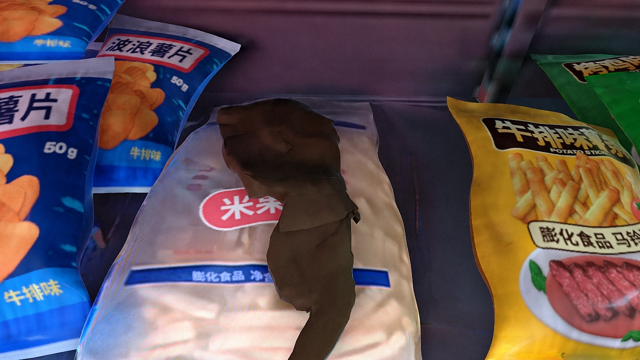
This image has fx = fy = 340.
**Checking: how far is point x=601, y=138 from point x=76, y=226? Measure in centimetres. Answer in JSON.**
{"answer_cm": 39.1}

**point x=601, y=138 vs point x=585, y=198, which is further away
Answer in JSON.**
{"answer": "point x=601, y=138"}

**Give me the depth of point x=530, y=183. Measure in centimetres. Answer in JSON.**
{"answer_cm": 21.9}

